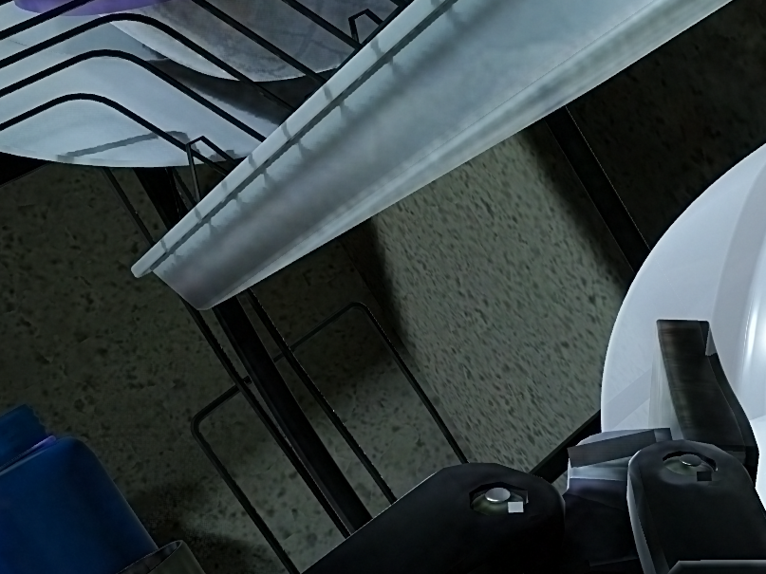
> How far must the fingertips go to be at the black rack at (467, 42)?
10.4 cm
